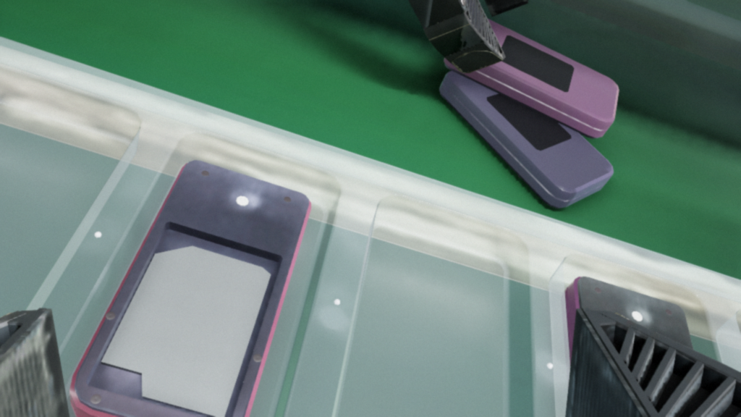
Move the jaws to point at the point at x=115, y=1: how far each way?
0.146 m to the left and 0.041 m up.

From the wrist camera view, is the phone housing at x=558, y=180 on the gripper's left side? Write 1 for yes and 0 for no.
0

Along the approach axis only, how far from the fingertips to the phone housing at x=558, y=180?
0.250 m.

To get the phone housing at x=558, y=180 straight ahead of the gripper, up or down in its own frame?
Down.

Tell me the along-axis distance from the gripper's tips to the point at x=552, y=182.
0.249 m.

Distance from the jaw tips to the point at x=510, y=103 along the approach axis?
0.300 m.

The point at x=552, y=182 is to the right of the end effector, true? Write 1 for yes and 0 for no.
1

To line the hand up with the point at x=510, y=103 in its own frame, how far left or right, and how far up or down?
0.088 m to the right and 0.018 m down.

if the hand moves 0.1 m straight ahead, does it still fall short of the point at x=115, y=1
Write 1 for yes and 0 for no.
1

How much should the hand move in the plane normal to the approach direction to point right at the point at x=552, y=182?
0.103 m to the right and 0.053 m down.

